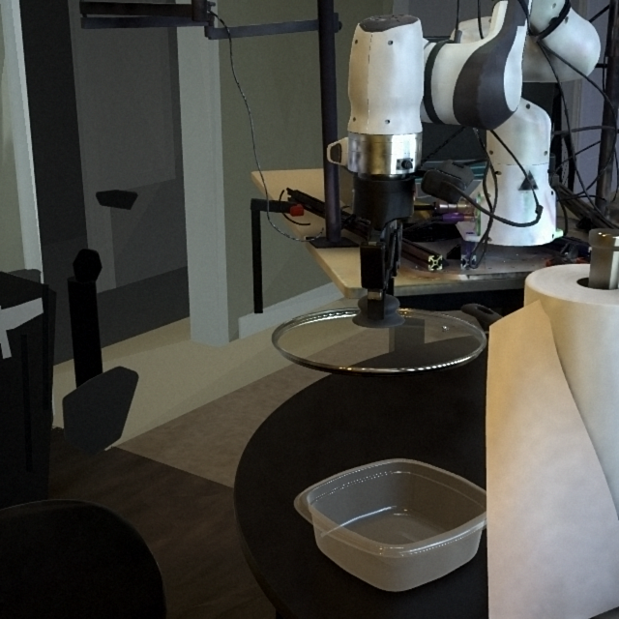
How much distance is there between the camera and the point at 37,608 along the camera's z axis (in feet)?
4.582

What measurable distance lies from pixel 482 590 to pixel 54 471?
2.120 metres

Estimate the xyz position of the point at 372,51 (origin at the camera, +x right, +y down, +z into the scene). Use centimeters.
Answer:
(7.2, -29.2, 115.4)

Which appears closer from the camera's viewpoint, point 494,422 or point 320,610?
point 494,422

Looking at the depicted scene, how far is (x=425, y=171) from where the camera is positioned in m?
1.205

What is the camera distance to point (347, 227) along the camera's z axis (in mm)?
2045

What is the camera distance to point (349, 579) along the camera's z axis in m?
0.968

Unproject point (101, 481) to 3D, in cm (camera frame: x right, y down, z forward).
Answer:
(-57.4, 47.2, 280.7)

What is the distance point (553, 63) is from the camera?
1.713m

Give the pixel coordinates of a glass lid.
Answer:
(365,350)

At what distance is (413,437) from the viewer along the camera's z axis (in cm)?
127.2

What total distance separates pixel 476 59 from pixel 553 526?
0.578 meters

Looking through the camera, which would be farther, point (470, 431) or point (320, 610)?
point (470, 431)

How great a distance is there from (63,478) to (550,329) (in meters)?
2.230

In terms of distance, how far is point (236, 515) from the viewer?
1.088m

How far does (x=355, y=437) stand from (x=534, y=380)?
0.463 metres

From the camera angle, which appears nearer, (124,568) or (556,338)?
(556,338)

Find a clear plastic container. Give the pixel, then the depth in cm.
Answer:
[410, 548], 90.7 cm

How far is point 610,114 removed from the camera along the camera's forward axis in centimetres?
201.7
